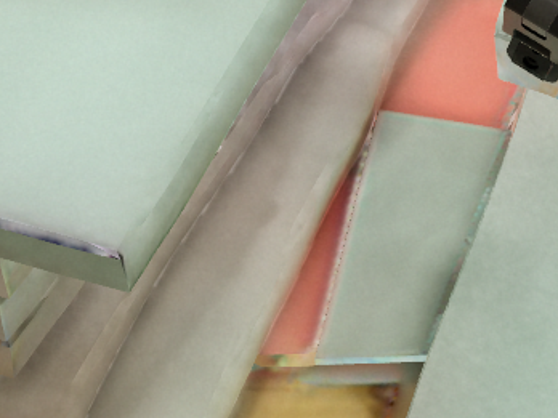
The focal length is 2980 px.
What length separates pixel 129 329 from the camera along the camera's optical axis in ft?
3.666

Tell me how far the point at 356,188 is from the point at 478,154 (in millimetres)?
50

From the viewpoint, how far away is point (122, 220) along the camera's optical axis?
0.933 metres

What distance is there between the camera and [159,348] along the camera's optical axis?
111.4cm

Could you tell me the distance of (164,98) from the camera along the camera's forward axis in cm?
97.3

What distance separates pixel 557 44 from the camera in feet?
3.302

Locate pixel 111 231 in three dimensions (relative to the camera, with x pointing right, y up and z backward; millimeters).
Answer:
(-52, -7, -929)

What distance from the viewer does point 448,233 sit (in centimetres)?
115.6

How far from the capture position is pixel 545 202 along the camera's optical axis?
45.25 inches

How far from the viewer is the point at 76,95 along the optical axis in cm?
97.5

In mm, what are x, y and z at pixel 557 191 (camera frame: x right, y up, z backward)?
(107, 7, -1152)

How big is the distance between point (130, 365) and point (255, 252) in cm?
6.6

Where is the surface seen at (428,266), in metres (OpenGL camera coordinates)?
(0.058, -0.022, -1.147)

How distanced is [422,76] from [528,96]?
0.051 meters

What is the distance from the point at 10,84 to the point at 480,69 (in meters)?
0.289

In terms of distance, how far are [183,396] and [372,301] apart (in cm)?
8.6

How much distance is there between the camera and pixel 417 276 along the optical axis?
45.06 inches
